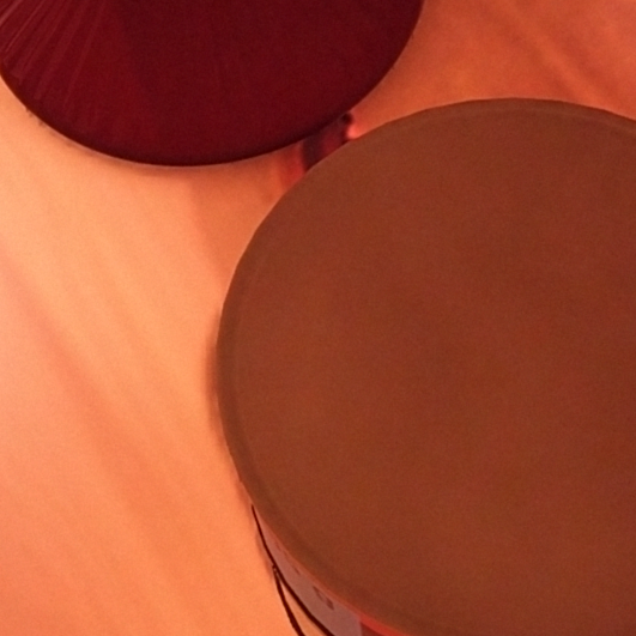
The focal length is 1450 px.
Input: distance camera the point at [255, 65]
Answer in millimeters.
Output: around 320 mm
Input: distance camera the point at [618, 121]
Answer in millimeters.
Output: around 175 mm
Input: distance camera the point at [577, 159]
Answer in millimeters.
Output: around 173 mm
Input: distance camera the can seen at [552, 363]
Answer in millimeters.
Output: around 162 mm
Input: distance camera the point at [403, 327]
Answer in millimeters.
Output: around 165 mm
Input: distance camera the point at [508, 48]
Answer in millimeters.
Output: around 338 mm
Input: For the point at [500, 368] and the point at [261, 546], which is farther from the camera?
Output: the point at [261, 546]
